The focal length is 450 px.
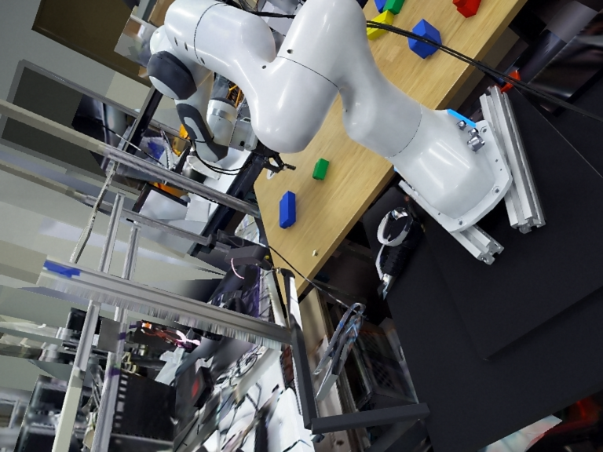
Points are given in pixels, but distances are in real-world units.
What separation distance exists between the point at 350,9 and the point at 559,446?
1.375 metres

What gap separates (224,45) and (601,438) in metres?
1.407

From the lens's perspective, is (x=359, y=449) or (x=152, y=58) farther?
(x=359, y=449)

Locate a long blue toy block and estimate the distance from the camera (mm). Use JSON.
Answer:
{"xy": [290, 216], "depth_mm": 1523}

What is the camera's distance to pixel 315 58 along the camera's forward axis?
648 mm

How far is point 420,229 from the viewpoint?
967 millimetres

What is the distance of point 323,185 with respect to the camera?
1.455 meters

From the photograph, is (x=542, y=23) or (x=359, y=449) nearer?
(x=359, y=449)

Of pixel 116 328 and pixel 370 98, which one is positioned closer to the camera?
pixel 370 98

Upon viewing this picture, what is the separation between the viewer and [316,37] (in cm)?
64.3

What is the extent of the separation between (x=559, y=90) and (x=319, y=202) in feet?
2.551

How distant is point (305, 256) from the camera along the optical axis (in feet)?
4.571

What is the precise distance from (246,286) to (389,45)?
0.964 meters

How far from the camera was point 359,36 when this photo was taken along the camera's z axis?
0.664 meters

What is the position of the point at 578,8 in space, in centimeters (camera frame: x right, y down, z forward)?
(51.3, -40.4, 83.6)

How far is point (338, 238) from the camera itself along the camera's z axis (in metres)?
1.283

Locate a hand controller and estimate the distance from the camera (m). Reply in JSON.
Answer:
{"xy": [403, 236], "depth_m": 0.953}

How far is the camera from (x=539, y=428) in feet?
4.596

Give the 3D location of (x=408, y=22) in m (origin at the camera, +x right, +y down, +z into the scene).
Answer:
(0.324, -0.616, 1.362)
